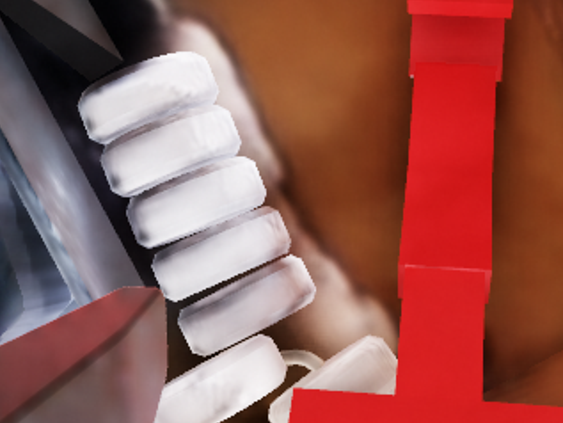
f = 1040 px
What is the depth value of point [256, 375], in mm? Answer: 213 millimeters.
What is the direct line distance between point [31, 260] and point [256, 375], in mm? Answer: 50 millimeters.
Distance of point [31, 260] from the lens, in mm? Answer: 206 millimeters.
how far away is point [245, 119] from the camera in this shot
(Unit: mm) Answer: 237 millimeters.
Which is nearer to the camera, would you say: point [409, 420] or point [299, 2]? Answer: Point [409, 420].
Give me the depth of point [166, 217]. (Unit: mm) Answer: 211 millimeters.
Depth reading at point [499, 319], in mm? Answer: 230 millimeters.
Could you tell me how far apart point [299, 2] and point [245, 119] really are, in mm? Answer: 29 millimeters.
